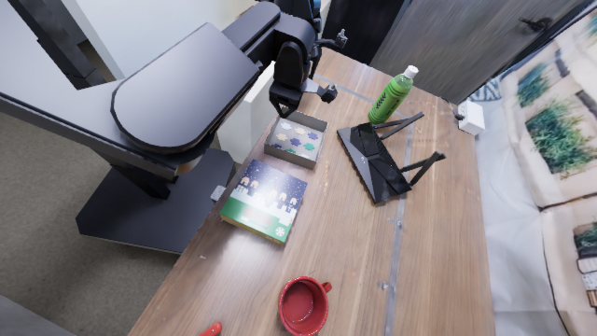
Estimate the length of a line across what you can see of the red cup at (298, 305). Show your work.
Real span: about 9.3 cm
Edges: (278, 302), (328, 310)
Apparent span = sqrt((328 - 278)^2 + (310 - 302)^2) = 51 px
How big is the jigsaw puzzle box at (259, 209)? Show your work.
Real span: about 16.1 cm
Edges: (250, 232), (278, 169)
Apparent span = sqrt((278 - 250)^2 + (232 - 169)^2) = 69 px
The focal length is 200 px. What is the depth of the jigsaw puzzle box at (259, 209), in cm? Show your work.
Distance from the camera = focal length * real span / apparent span = 200 * 16.1 / 69 = 46.7 cm
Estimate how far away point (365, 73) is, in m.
0.877
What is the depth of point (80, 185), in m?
1.249
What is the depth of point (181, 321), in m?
0.382
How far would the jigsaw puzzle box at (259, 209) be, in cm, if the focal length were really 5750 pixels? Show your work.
Distance from the camera = focal length * real span / apparent span = 5750 * 16.1 / 69 = 1341.7 cm
